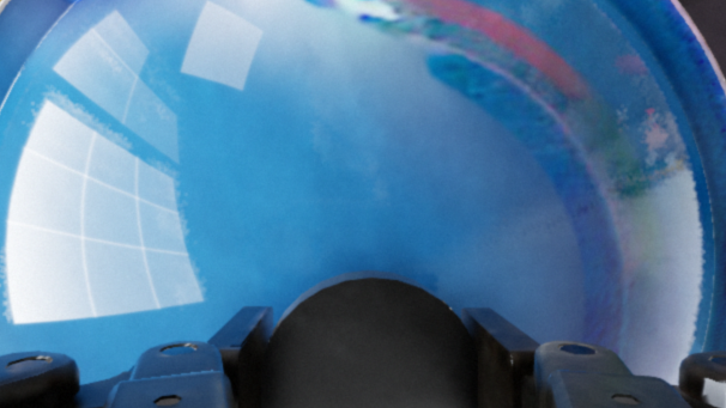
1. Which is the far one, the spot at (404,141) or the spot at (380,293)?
spot at (404,141)
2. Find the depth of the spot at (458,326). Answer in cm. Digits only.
10.1
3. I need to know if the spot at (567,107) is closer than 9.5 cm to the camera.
nope
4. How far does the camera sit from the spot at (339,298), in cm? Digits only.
9.9
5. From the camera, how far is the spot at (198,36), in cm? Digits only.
15.4
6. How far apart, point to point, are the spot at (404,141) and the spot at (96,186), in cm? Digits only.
9.3
